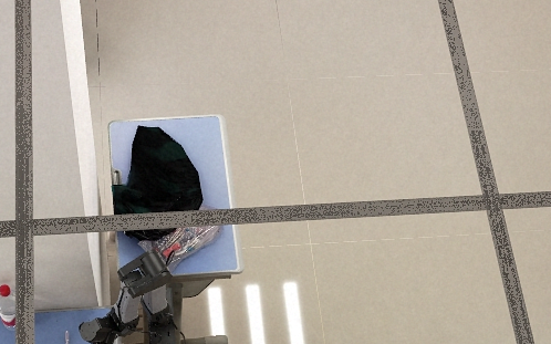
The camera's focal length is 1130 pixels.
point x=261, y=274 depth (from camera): 4.48 m
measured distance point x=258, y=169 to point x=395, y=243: 0.65 m
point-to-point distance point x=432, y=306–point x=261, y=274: 0.69 m
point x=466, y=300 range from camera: 4.50 m
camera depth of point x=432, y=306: 4.47 m
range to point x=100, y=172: 4.65 m
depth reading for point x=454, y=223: 4.67 m
